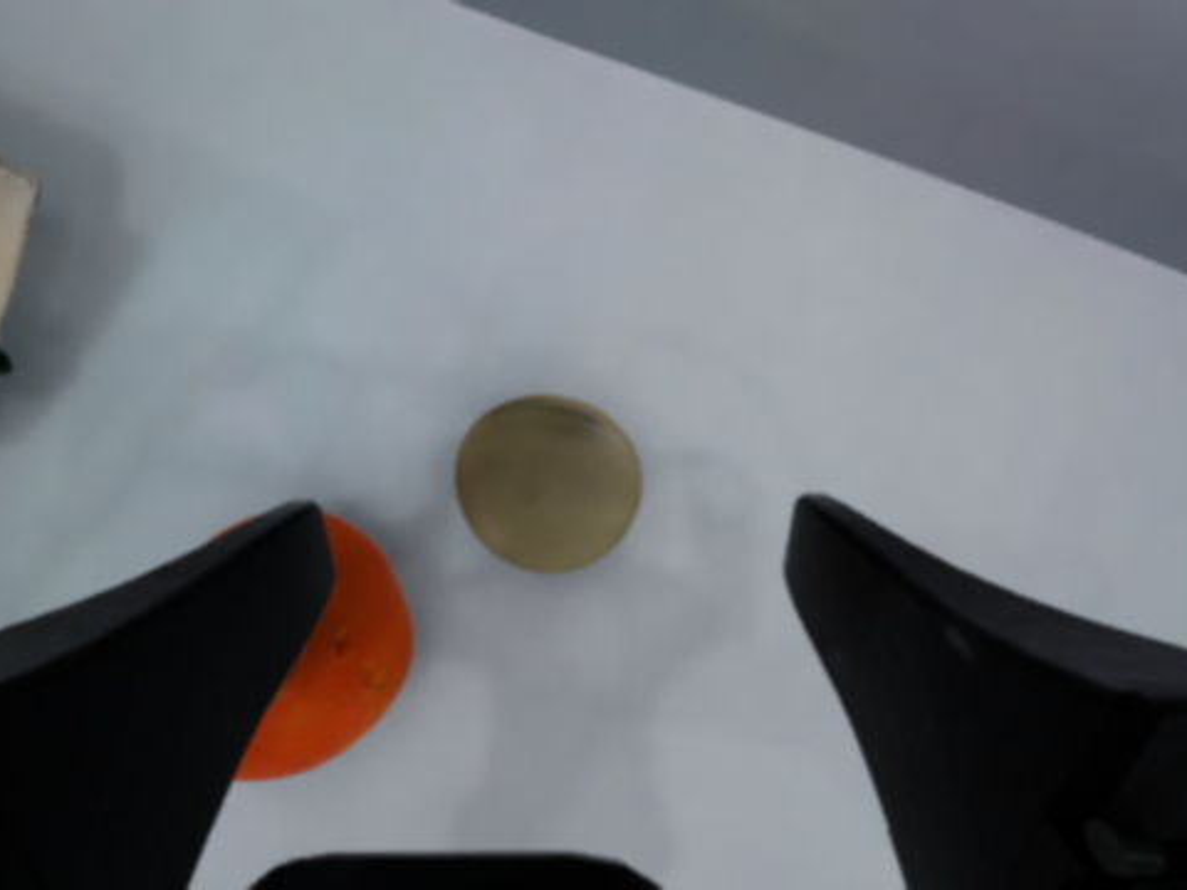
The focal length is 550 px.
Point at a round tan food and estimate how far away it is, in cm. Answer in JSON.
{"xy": [589, 483], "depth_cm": 19.3}
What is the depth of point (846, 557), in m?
0.094
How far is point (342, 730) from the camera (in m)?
0.177
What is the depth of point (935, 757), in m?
0.071
